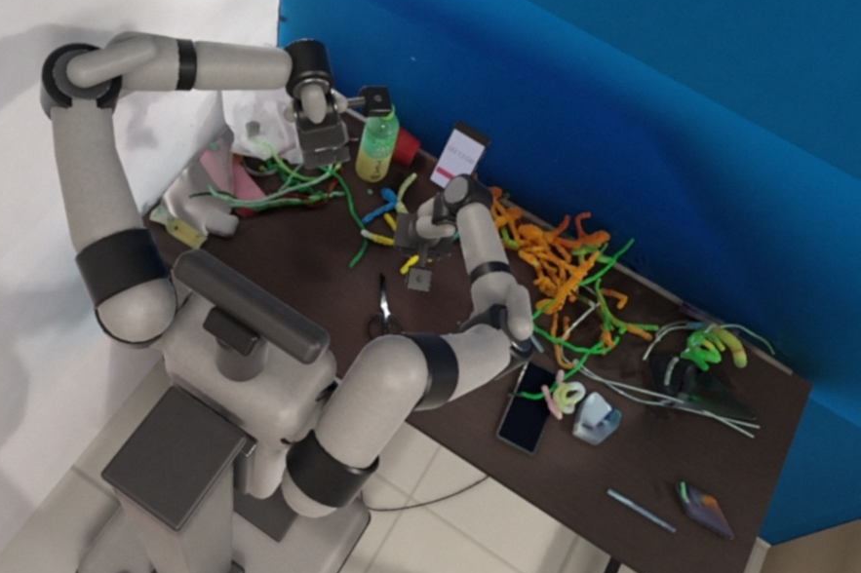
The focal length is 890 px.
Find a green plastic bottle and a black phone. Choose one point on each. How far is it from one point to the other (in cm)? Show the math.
Green plastic bottle: at (369, 154), depth ≈ 169.4 cm
Black phone: at (519, 415), depth ≈ 156.0 cm
Offset in the image plane ≈ 53.4 cm
Depth offset = 169.4 − 156.0 = 13.4 cm
Total distance = √(offset in the image plane² + depth offset²) = √(53.4² + 13.4²) = 55.1 cm
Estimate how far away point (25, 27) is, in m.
1.089
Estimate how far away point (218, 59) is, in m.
1.079
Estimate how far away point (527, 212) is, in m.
1.775
